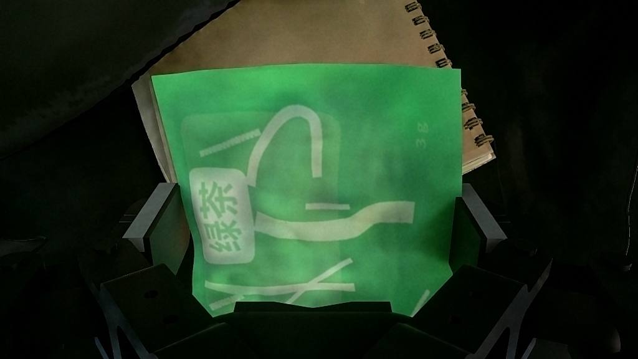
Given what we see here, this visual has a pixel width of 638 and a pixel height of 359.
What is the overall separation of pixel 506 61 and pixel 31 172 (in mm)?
240

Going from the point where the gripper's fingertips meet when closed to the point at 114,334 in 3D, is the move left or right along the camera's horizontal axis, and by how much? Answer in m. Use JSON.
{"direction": "left", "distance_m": 0.039}

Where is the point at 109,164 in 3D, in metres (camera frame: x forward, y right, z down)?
(0.263, -0.105, -0.007)

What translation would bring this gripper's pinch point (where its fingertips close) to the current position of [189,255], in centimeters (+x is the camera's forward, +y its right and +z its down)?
(8.0, -6.0, 2.8)

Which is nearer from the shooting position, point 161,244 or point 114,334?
point 114,334

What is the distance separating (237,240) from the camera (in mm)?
160

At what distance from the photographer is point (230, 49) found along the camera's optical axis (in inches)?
10.22

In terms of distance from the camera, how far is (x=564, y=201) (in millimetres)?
234

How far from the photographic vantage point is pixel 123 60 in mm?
137

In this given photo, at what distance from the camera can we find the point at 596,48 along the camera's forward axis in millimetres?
238

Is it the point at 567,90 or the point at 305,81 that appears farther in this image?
the point at 567,90

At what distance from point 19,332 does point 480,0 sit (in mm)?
249

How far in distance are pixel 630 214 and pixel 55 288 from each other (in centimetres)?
22.0

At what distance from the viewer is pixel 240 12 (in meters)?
0.263

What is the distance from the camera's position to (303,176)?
0.148 meters

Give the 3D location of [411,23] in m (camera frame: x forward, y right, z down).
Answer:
(0.253, 0.045, -0.075)

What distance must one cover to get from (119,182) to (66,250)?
0.040 meters

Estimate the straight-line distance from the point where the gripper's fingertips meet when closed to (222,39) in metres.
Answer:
0.129

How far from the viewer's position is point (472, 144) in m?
0.237

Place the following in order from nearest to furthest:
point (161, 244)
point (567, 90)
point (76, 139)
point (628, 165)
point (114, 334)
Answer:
point (114, 334) → point (161, 244) → point (628, 165) → point (567, 90) → point (76, 139)

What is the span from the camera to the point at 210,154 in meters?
0.150

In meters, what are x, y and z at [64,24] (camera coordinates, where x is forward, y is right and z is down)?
(0.124, -0.060, -0.037)

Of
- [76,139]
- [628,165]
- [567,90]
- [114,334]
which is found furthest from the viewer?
[76,139]

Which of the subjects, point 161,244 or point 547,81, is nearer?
point 161,244

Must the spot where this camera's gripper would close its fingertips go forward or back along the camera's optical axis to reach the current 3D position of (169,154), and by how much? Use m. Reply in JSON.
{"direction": "forward", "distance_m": 0.076}

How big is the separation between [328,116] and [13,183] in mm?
195

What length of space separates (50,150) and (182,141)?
14.9cm
